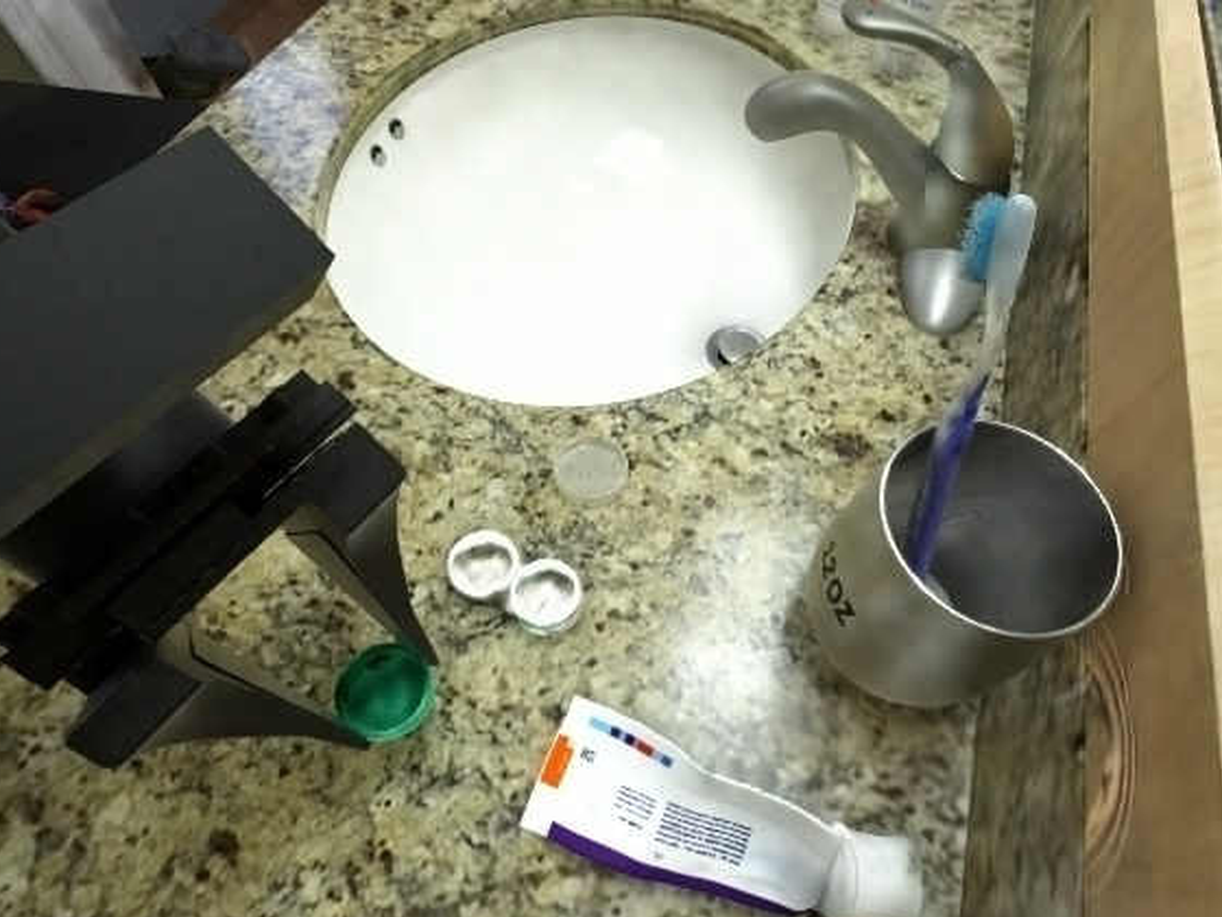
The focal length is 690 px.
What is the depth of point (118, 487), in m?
0.15
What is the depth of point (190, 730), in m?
0.16
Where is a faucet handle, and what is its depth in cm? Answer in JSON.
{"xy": [972, 116], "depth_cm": 36.1}
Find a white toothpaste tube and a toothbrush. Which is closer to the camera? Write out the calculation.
White toothpaste tube: at (673, 813), depth ≈ 26.2 cm
Toothbrush: at (996, 217), depth ≈ 19.1 cm
Comparison: 19.1 < 26.2
Closer to the camera: toothbrush
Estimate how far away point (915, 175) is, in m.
0.40
